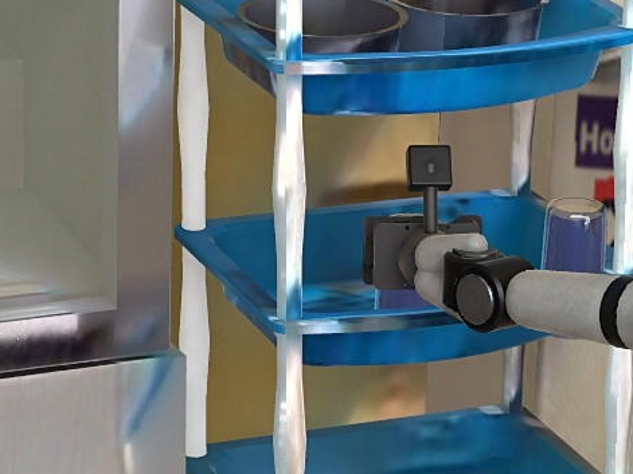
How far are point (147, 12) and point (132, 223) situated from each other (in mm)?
217

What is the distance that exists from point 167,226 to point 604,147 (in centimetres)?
53.5

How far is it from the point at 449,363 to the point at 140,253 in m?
0.679

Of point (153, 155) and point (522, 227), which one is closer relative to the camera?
point (153, 155)

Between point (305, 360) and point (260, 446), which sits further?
point (260, 446)

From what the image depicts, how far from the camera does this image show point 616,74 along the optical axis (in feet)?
10.099

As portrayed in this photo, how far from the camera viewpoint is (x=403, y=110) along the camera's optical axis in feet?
9.021

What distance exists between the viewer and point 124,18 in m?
2.768

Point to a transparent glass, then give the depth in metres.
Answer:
(586, 250), 2.887 metres

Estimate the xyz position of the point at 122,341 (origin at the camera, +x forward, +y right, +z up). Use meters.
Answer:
(2.883, -0.196, -0.106)

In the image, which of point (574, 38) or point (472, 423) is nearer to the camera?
point (574, 38)

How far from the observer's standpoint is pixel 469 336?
9.331ft

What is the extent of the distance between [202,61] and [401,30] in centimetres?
20.9

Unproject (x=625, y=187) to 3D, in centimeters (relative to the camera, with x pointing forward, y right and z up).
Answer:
(287.0, 31.2, 5.0)

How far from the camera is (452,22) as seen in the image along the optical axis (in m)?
2.849

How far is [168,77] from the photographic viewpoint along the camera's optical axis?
2.807 metres

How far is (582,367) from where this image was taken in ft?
10.488

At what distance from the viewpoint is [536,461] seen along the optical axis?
3147 millimetres
